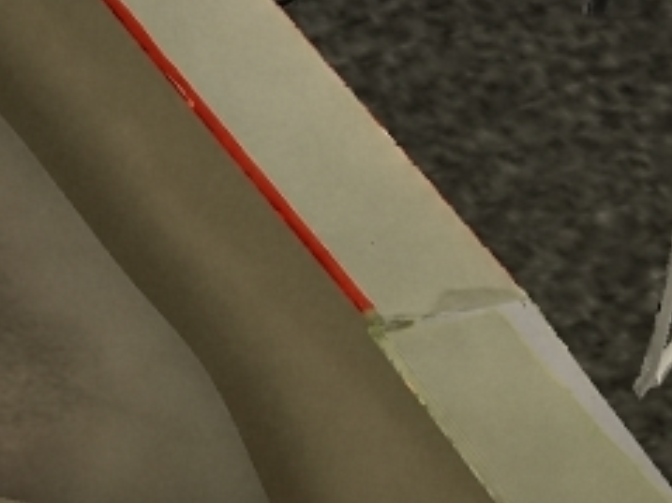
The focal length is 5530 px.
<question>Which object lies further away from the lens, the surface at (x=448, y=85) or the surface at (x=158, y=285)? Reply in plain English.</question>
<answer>Seen from the camera, of the surface at (x=448, y=85) and the surface at (x=158, y=285) the further one is the surface at (x=448, y=85).</answer>
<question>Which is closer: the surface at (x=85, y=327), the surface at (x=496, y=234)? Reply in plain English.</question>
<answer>Comparing the surface at (x=85, y=327) with the surface at (x=496, y=234), the nearer to the camera is the surface at (x=85, y=327).</answer>
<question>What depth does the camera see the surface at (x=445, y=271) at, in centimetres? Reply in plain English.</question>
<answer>The z-distance from the camera to the surface at (x=445, y=271) is 55.6 centimetres.</answer>
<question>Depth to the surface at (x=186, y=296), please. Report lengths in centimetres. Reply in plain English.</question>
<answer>The camera depth at the surface at (x=186, y=296) is 63.6 centimetres.</answer>
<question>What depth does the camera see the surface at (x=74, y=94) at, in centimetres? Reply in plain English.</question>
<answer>Relative to the camera, the surface at (x=74, y=94) sits at a depth of 64.6 centimetres.</answer>
